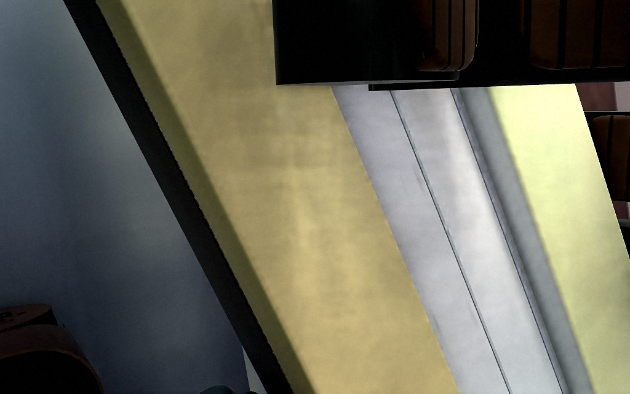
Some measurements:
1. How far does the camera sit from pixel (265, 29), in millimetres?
79
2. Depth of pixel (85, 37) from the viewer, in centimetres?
9.0
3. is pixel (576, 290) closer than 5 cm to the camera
No
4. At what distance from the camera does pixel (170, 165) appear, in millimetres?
86
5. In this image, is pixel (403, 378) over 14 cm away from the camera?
No
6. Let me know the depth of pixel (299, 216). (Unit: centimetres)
8.2
